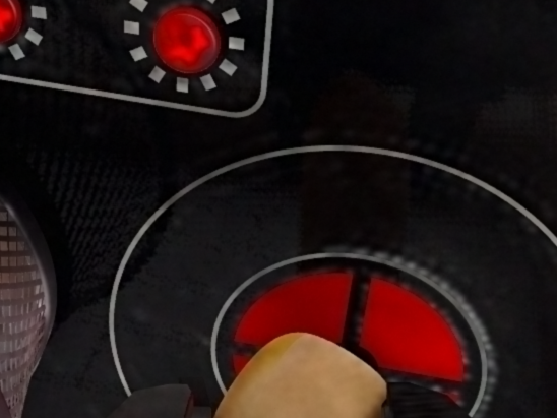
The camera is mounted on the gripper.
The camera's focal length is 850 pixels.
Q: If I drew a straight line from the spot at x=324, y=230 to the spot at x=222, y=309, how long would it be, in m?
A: 0.031m.
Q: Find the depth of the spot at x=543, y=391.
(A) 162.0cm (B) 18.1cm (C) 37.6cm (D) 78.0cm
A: B
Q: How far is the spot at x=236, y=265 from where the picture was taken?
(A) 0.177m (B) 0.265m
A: A
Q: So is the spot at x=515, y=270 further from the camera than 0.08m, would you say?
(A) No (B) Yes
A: B
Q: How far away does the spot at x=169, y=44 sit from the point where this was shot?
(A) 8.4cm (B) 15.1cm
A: B
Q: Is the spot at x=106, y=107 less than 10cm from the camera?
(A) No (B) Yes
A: A
